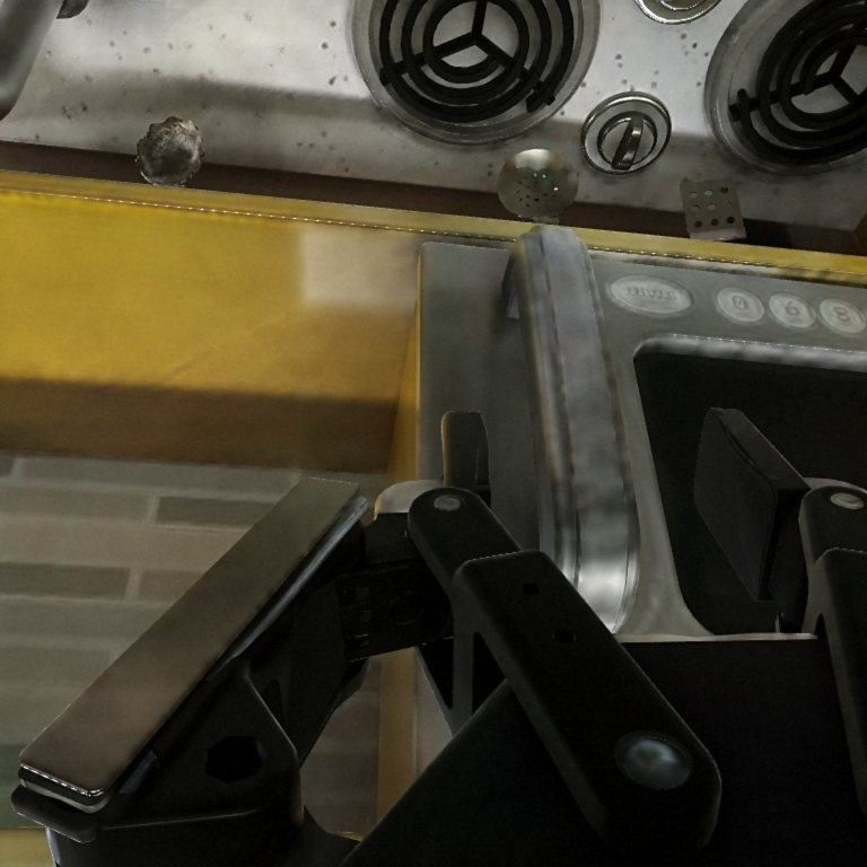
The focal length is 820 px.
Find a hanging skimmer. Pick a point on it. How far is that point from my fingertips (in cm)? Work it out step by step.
Where the fingertips would meet: at (588, 443), depth: about 17.0 cm
Hanging skimmer: at (516, 166), depth: about 44.5 cm
Forward = object depth - fingertip depth = 44.5 - 17.0 = 27.5 cm
Right of the fingertips: about 1.3 cm
Down from the fingertips: about -14.7 cm
Total distance = sqrt(forward^2 + right^2 + down^2) = sqrt(27.5^2 + 1.3^2 + (-14.7)^2) = 31.2 cm
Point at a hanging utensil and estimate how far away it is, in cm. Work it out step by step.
Pixel: (712, 185)
Edges: (685, 216), (739, 206)
Size in pixels = sqrt((739 - 685)^2 + (216 - 206)^2) = 55 px
Real size: about 2.8 cm
Distance from the camera = focal length * real size / size in pixels = 820 * 2.8 / 55 = 41.7 cm
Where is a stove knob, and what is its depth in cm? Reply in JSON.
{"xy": [624, 150], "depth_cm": 48.1}
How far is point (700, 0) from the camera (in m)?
0.42
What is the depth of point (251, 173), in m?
0.51
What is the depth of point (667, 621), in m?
0.18
